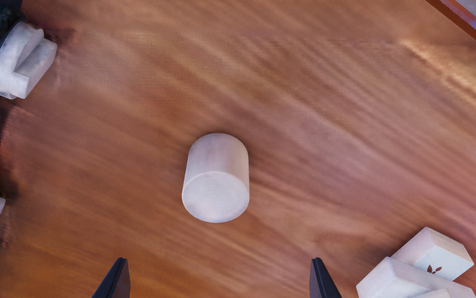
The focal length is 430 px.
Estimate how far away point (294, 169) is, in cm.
21.4
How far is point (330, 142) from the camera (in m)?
0.205
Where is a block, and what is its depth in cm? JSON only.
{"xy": [442, 259], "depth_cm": 23.1}
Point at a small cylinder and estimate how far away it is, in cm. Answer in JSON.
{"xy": [204, 189], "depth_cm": 18.1}
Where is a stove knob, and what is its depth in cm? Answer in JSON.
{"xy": [29, 57], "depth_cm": 15.8}
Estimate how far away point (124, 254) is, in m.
0.249
